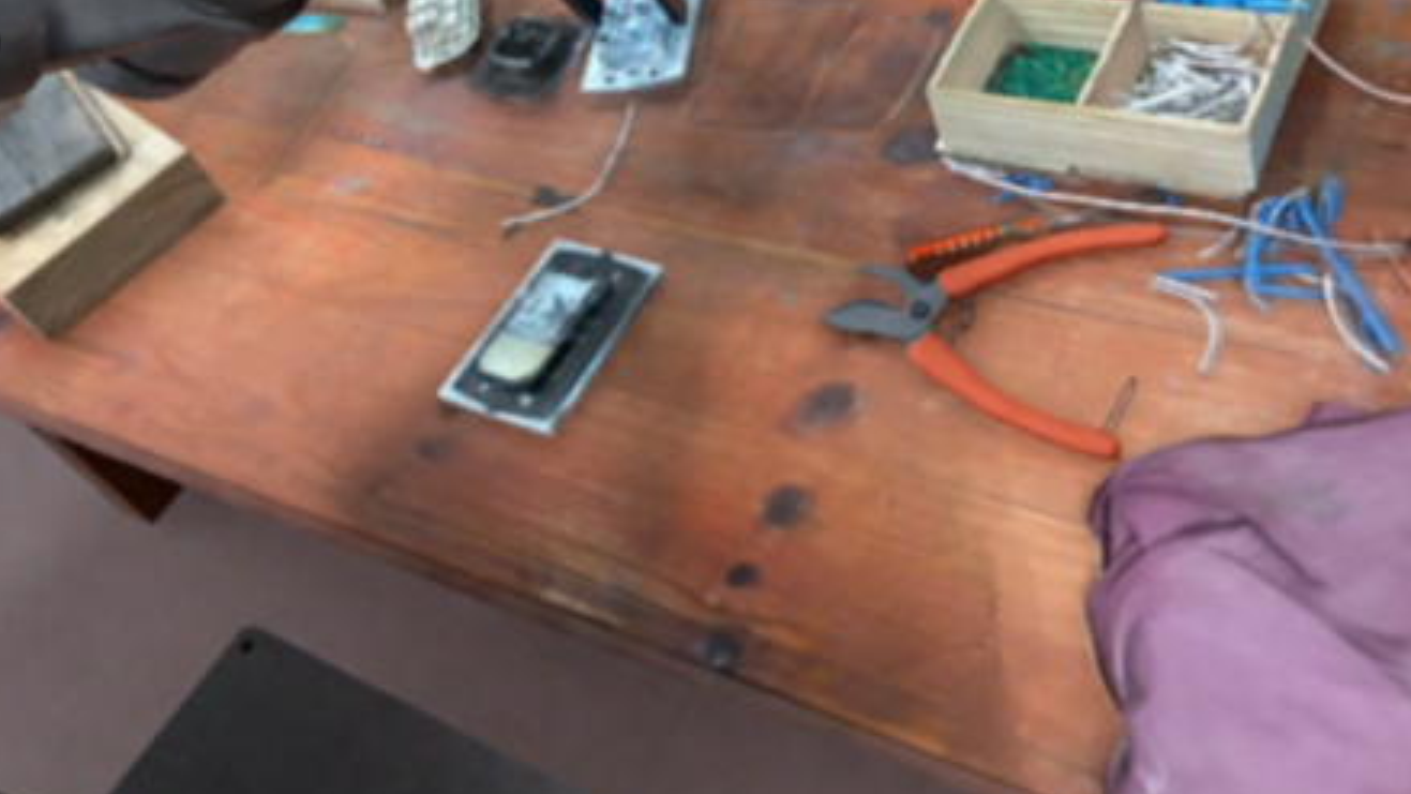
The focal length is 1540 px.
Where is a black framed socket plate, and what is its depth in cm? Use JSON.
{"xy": [560, 348], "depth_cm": 86.3}
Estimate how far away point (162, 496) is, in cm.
194.1
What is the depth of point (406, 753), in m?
1.309
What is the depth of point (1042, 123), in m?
0.854
